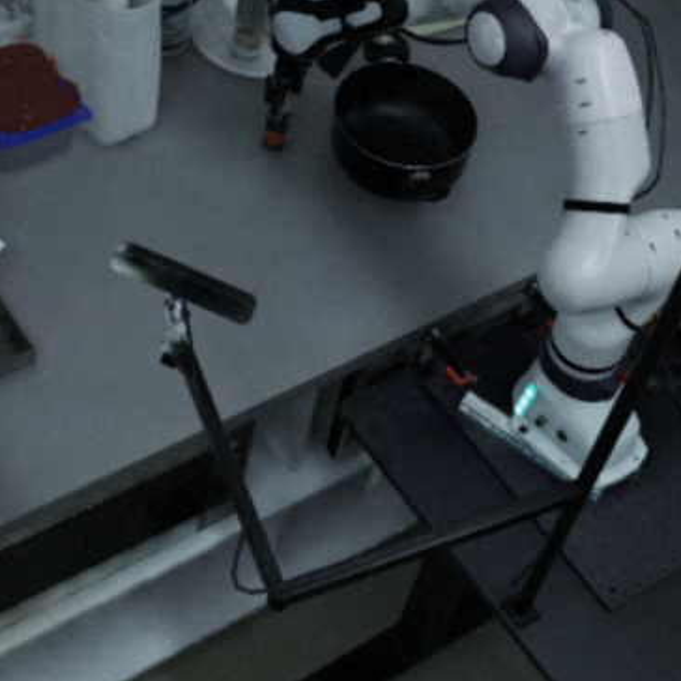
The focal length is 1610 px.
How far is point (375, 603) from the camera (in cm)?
333.1
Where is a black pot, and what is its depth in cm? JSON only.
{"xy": [399, 105], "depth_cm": 279.3}
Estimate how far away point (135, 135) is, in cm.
263.5
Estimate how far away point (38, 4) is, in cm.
249.2
